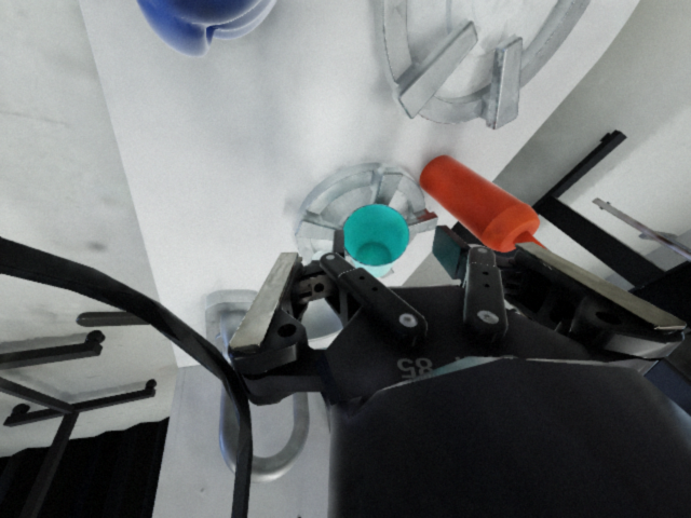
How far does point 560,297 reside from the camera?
95 mm

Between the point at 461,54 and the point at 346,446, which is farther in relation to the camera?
the point at 461,54

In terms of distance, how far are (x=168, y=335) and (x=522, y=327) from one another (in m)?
0.109

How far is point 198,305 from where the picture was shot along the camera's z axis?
0.832 feet

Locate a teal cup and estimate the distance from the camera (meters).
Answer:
[379,247], 0.229 meters

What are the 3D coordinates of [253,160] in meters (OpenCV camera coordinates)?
(-0.064, -0.068, 0.156)

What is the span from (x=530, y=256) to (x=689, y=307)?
66.9 cm

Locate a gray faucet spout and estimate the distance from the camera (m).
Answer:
[259,466], 0.218 m

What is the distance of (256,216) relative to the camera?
0.190 m

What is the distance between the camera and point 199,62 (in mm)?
115

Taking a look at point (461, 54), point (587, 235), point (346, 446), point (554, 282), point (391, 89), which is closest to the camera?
point (346, 446)

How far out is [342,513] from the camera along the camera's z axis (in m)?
0.040

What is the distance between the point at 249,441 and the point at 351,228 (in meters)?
0.142

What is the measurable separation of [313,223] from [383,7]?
12.5 centimetres

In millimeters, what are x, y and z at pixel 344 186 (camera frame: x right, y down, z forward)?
(0, -57, 178)

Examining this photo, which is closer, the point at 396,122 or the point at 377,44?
the point at 377,44

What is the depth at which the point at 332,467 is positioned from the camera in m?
0.051

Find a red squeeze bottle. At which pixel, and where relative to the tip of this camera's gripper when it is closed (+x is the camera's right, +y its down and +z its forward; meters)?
[462,190], offset (0.055, -0.033, -0.002)

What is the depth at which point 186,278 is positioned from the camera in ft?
0.719

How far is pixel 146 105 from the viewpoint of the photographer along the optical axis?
12.1 cm
